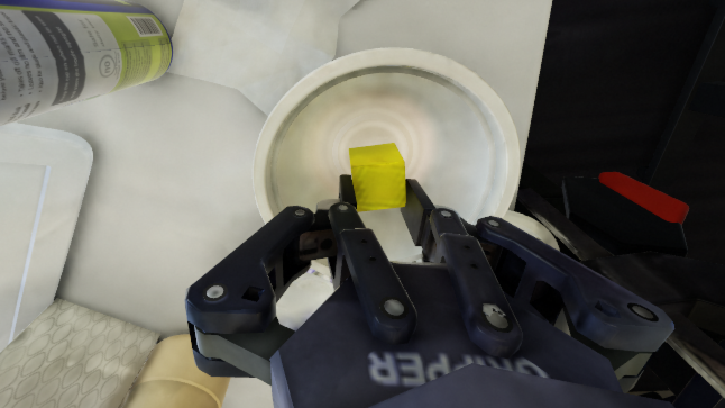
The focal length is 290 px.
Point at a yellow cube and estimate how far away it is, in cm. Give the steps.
Pixel: (370, 193)
Edge pixels: (375, 145), (383, 208)
Span in pixels = √((383 - 375)² + (208 - 145)²) = 64 px
True span ≈ 3.9 cm
Distance = focal length · true span / span in pixels = 290 · 3.9 / 64 = 17.7 cm
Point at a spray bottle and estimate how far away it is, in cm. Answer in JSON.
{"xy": [10, 52], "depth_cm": 9.5}
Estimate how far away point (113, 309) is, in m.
0.31
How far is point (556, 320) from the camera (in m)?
0.10
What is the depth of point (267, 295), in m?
0.08
